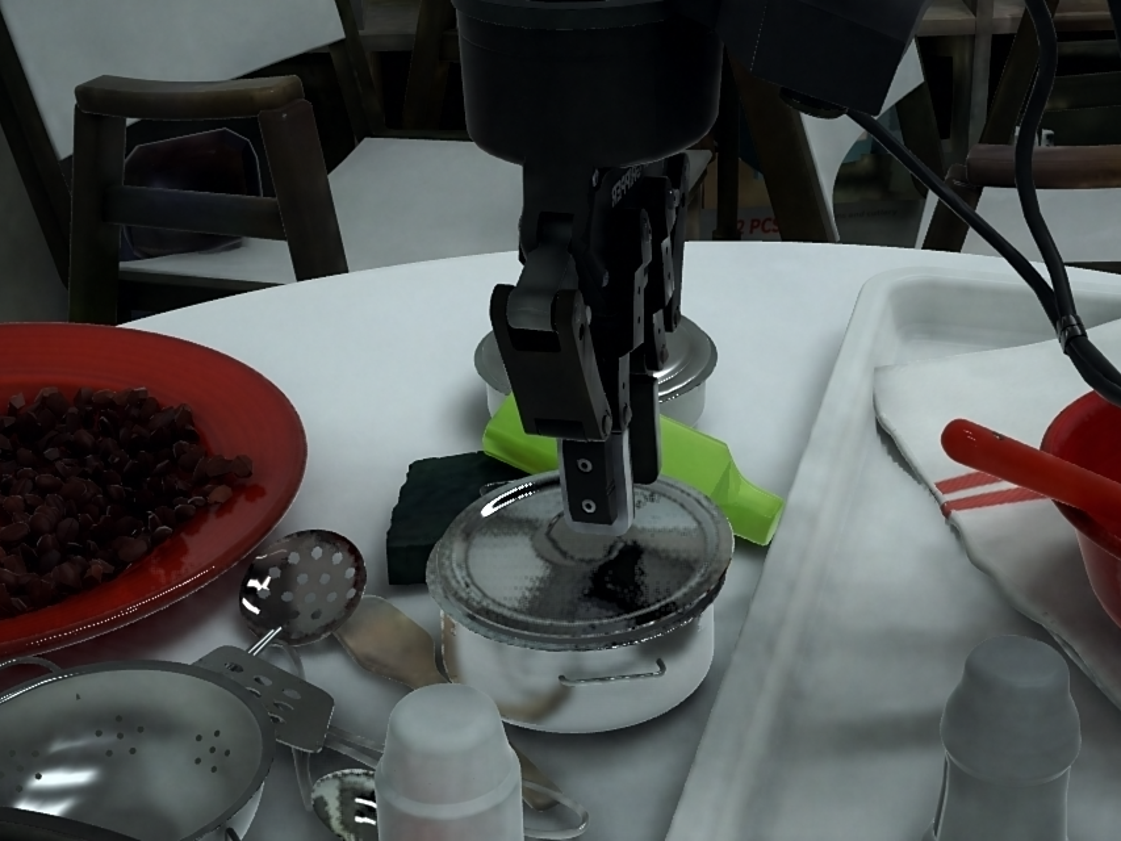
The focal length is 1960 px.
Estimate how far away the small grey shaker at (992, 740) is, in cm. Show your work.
True size ≈ 3.8 cm
Edges: (939, 733), (1078, 752)
Size in pixels = √((1078 − 939)² + (752 − 733)²) = 140 px
Depth = focal length × true size / size in pixels = 1960 × 3.8 / 140 = 53.2 cm
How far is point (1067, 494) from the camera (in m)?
0.618
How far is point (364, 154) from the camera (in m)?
2.068
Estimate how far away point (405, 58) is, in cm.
246.1
